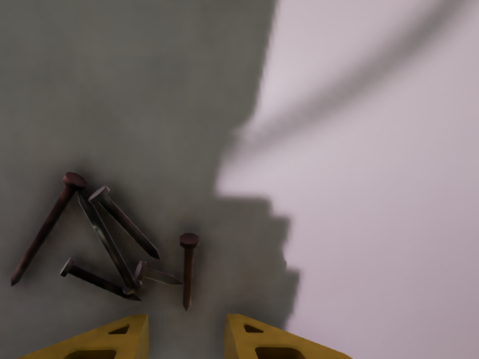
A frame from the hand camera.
Input: How far must the jaws travel forward to reach the level of pixel (247,23)?
Output: It's 9 millimetres.
Input: How far must the jaws travel forward to reach the level of pixel (314,84)?
Output: It's 8 millimetres.
Input: How far must the jaws travel forward to reach the level of pixel (220,54)?
Output: It's 9 millimetres.
